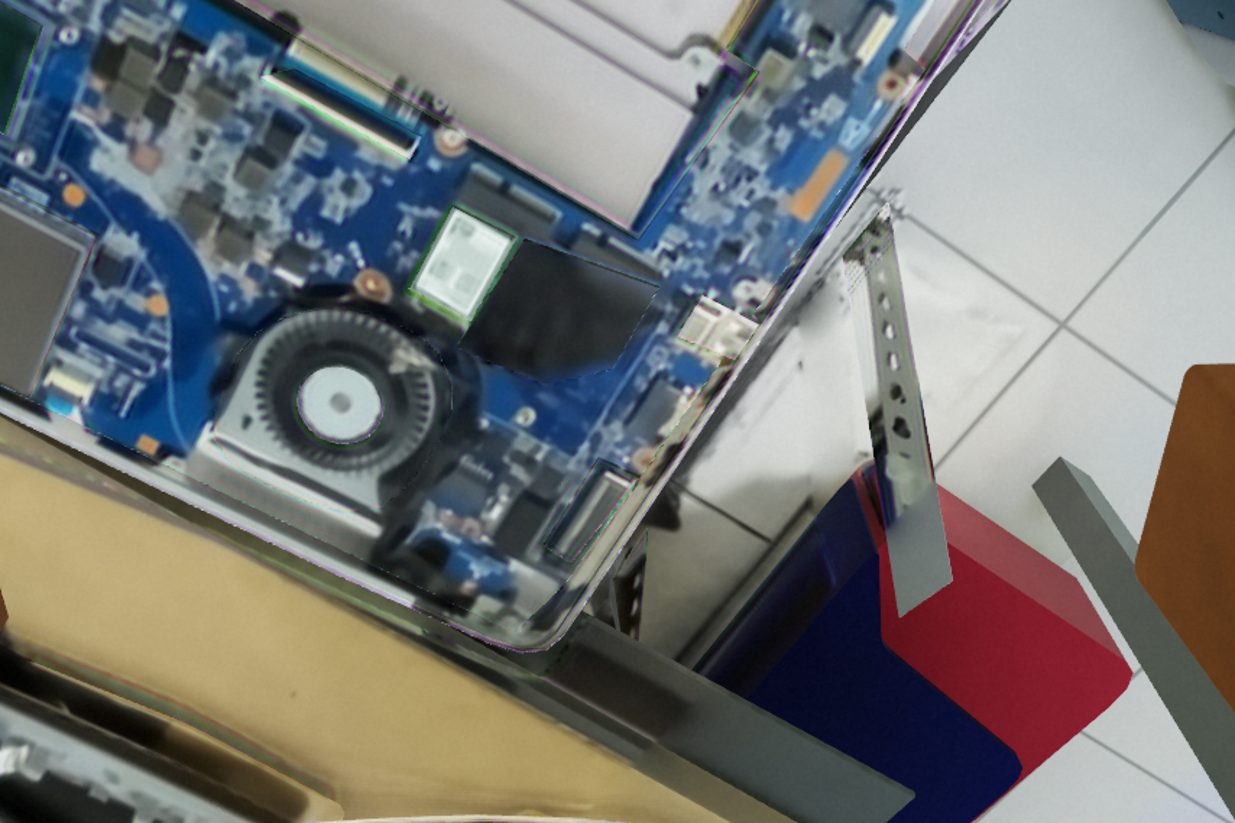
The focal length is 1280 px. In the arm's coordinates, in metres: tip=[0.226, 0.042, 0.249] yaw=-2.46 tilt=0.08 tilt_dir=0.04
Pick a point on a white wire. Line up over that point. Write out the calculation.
White wire: at (603, 822)
Where the gripper would land: (610, 10)
Offset right in the image ~ -0.002 m
Offset up in the image ~ -0.212 m
Image right, in the arm's axes = (cos(yaw), sin(yaw)) = (cos(-2.46), sin(-2.46)) = (-0.777, -0.630)
Image up, in the arm's axes = (-sin(yaw), cos(yaw)) = (0.630, -0.777)
Move = offset right * image right + offset up * image up = -0.002 * (-0.777, -0.630) + (-0.212) * (0.630, -0.777) = (-0.132, 0.166) m
Target = tip + move = (0.226, 0.042) + (-0.132, 0.166) = (0.094, 0.208) m
Distance to move = sqrt((-0.132)**2 + 0.166**2) = 0.212 m
Already lined up (within 0.02 m)? 0.212 >= 0.02, so no
